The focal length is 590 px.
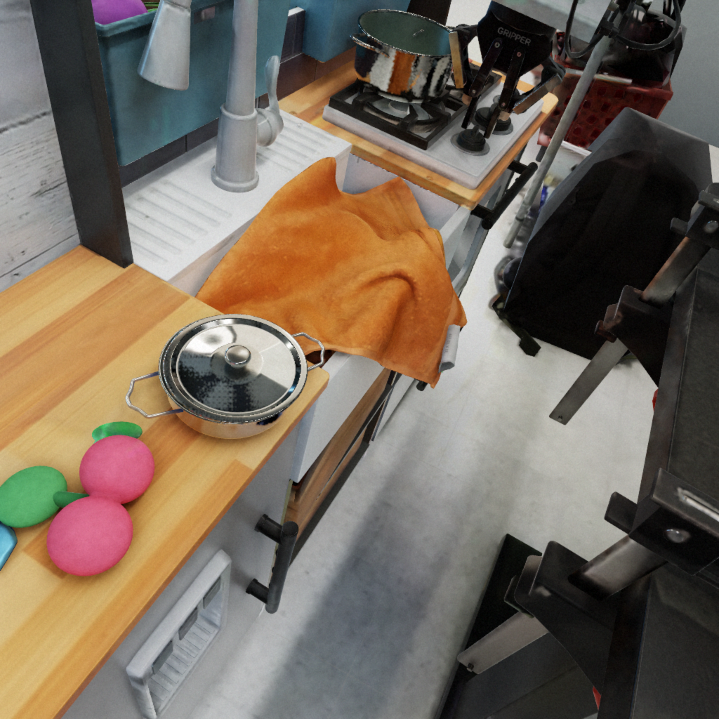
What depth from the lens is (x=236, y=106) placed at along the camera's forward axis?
1.781ft

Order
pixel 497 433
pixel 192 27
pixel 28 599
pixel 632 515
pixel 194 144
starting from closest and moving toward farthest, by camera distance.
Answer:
1. pixel 632 515
2. pixel 28 599
3. pixel 192 27
4. pixel 194 144
5. pixel 497 433

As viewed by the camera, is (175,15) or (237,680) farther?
(237,680)

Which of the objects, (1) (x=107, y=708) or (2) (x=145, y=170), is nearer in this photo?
(1) (x=107, y=708)

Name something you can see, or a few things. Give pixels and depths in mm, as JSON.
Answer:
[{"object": "orange towel", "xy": [401, 314], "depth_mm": 573}, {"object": "steel pan", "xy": [223, 429], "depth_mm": 391}, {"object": "stove knob", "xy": [473, 139], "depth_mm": 715}, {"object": "steel pot", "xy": [398, 69], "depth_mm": 686}, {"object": "steel lid", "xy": [210, 364], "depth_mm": 405}, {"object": "tap spout", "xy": [172, 15], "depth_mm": 423}]

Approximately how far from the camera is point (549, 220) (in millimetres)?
1368

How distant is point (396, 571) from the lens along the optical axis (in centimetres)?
97.1

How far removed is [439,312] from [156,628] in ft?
1.193

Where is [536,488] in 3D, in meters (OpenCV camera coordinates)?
(0.342, 0.249, 1.136)

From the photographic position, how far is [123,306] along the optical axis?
0.468 meters

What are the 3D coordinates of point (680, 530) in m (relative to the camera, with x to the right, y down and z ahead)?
(0.121, 0.064, 0.221)

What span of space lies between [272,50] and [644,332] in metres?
0.458

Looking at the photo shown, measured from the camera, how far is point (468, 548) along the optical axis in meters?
1.025

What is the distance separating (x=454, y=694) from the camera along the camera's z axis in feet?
2.724

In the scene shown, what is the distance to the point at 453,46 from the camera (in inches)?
25.57

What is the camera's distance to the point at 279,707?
81.1 centimetres

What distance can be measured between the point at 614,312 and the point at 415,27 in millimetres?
502

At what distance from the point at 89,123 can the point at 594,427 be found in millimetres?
1149
